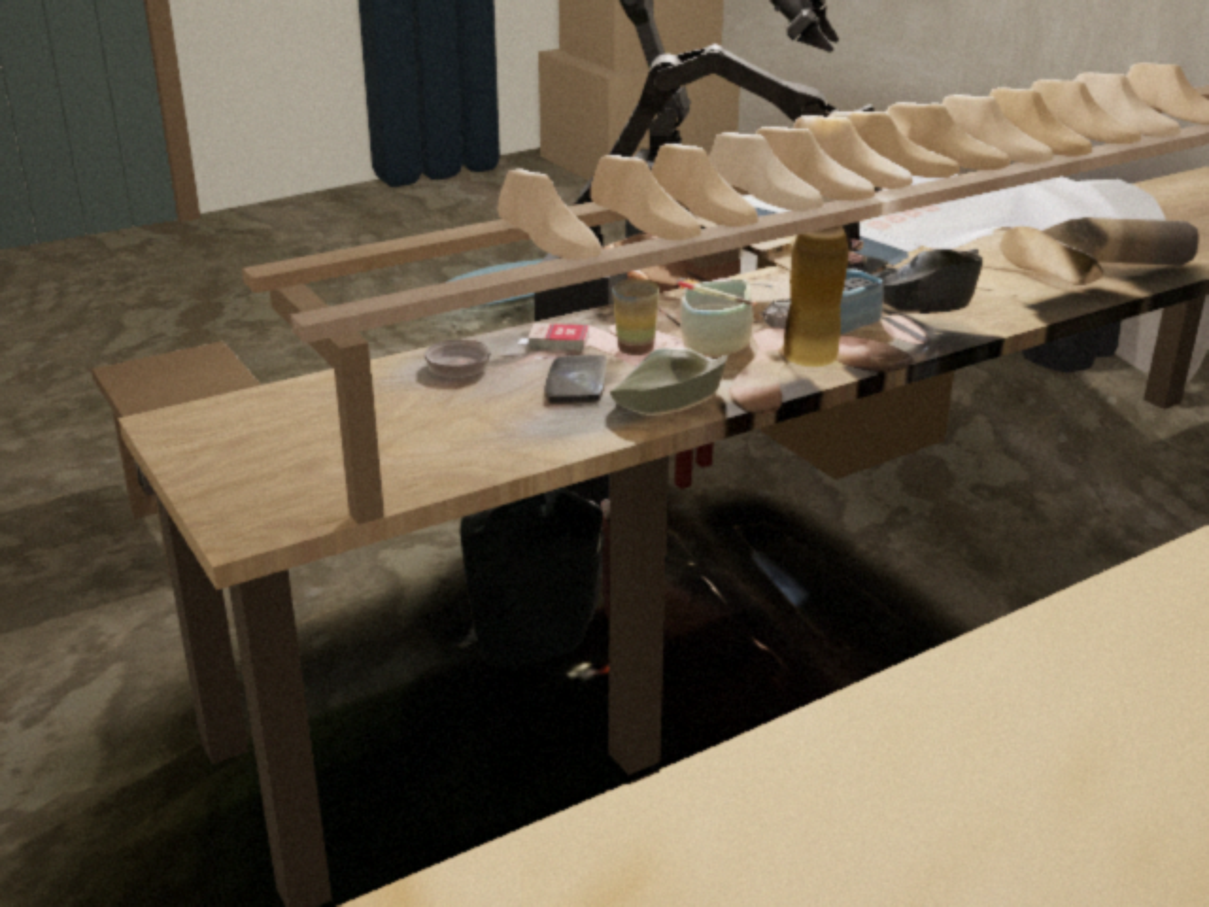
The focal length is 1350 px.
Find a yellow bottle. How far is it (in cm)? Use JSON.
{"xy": [813, 263], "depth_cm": 197.1}
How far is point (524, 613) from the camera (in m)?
2.312
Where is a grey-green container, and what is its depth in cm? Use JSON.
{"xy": [677, 378], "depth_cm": 189.2}
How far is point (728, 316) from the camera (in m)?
2.052
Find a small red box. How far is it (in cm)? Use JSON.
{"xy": [537, 335], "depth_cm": 211.7}
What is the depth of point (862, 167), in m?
2.016
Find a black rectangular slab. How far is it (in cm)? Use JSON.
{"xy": [565, 382], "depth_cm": 198.2}
